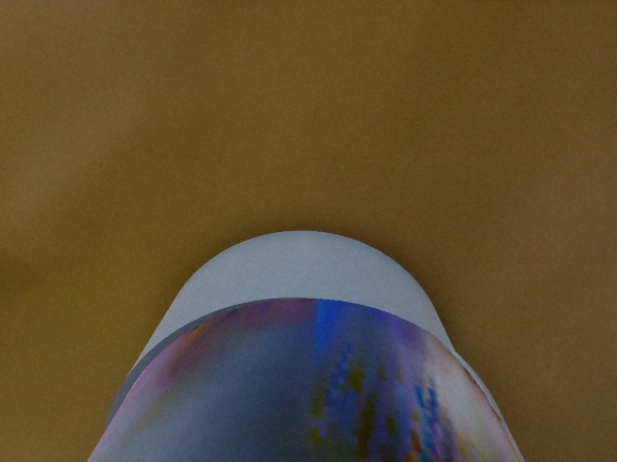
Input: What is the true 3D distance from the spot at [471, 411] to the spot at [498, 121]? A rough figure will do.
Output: about 8 cm
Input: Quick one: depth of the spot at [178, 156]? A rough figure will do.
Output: about 15 cm
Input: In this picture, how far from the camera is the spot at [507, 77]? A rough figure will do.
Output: about 14 cm
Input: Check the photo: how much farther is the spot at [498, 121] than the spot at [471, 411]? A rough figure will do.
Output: about 6 cm
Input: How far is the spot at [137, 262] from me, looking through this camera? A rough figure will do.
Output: about 15 cm
